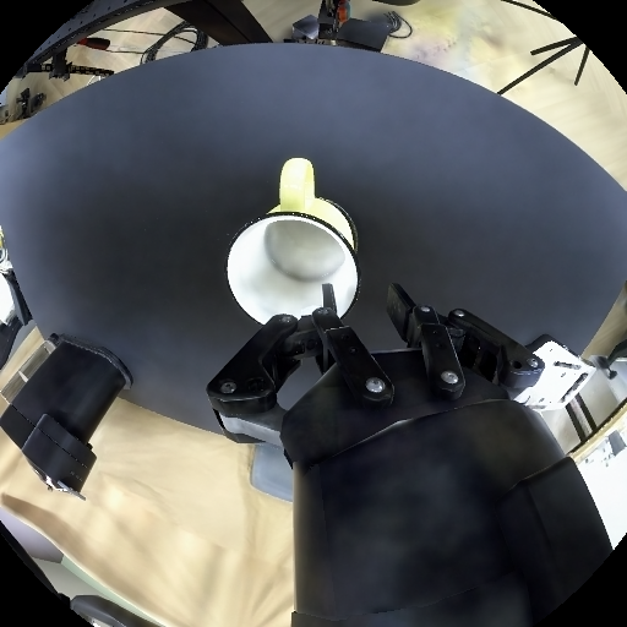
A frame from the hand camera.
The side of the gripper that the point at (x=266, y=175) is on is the left.
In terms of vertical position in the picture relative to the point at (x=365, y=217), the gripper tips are further down.
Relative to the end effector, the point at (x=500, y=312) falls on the right.
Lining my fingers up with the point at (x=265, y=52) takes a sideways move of 7.5 cm to the left.
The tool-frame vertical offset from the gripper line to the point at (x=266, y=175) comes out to 8.2 cm up.
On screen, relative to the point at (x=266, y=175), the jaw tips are lower.
